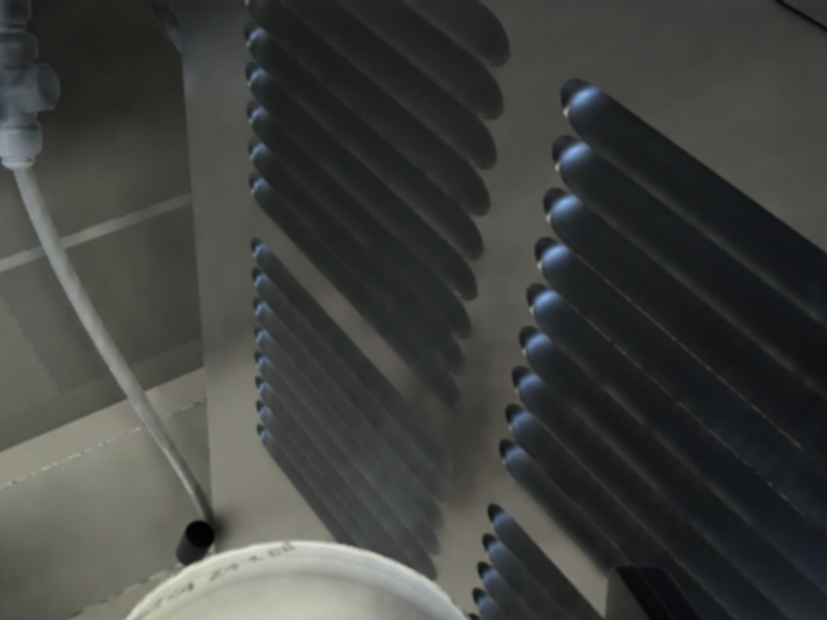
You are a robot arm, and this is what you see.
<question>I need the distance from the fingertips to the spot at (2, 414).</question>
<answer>Approximately 36.1 cm</answer>
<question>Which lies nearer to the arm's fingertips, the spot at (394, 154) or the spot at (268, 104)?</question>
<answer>The spot at (394, 154)</answer>
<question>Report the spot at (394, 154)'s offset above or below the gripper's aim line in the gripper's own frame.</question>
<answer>5.1 cm up</answer>
